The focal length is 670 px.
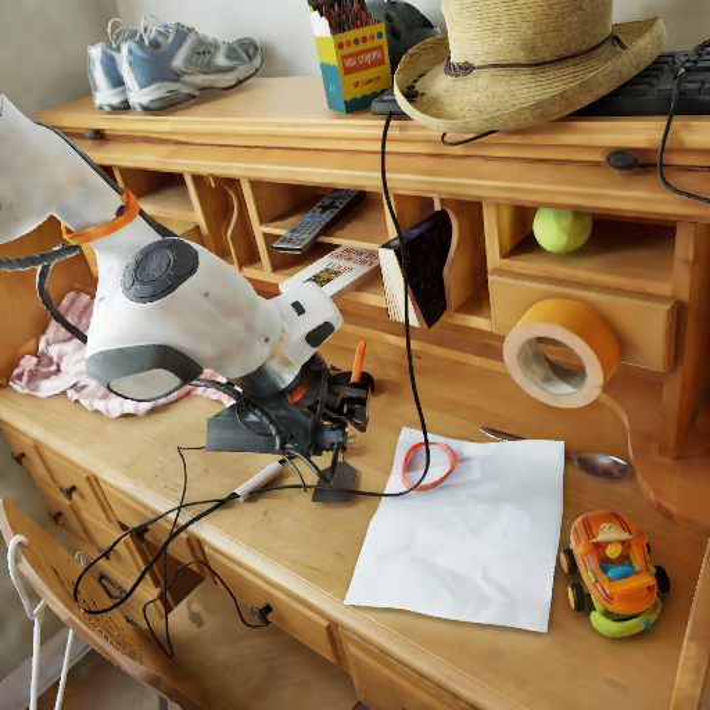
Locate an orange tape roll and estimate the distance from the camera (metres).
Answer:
(603, 345), 0.713 metres

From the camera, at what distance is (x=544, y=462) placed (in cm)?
84.1

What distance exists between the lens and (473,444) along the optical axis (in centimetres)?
89.8

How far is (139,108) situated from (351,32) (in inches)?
16.01

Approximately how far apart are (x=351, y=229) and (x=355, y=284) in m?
0.081

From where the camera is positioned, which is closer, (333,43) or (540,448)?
(333,43)

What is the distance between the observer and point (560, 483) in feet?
2.652

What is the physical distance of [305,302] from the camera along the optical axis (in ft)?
2.214

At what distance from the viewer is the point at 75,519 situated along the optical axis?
1302 millimetres

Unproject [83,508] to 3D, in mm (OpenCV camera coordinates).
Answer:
(-500, 283, 1241)

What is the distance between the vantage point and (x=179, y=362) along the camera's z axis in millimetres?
607

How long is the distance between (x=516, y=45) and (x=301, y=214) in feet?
1.628

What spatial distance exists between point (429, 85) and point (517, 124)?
157 mm

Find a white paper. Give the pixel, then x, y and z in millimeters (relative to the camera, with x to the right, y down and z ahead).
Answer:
[486,541], at (147, 209, 756)

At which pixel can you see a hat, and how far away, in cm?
(486, 54), 64.8 cm

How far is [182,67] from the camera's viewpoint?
101.5cm

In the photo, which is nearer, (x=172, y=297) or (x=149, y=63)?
(x=172, y=297)

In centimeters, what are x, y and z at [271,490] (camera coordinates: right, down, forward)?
(-11.0, 17.8, 88.4)

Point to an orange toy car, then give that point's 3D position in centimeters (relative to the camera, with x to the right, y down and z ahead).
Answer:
(599, 559), at (24.9, 20.8, 68.6)

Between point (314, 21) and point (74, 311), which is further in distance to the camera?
point (74, 311)

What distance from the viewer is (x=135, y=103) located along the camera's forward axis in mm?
1007
